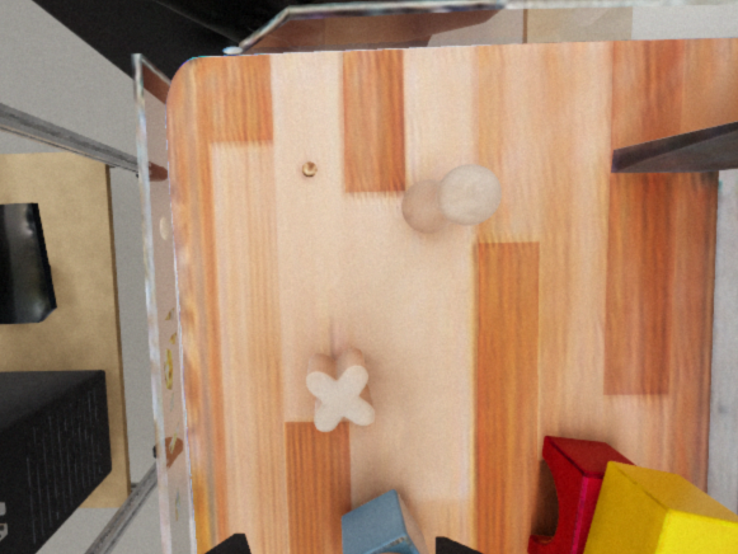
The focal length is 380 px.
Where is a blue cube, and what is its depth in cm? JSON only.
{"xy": [374, 536], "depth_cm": 16.3}
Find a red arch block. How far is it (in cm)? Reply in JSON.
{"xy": [560, 550], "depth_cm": 16.0}
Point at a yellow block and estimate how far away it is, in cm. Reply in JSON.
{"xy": [687, 547], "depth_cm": 12.2}
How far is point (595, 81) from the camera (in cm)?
16.8
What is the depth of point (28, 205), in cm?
19.8
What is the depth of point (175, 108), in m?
0.174
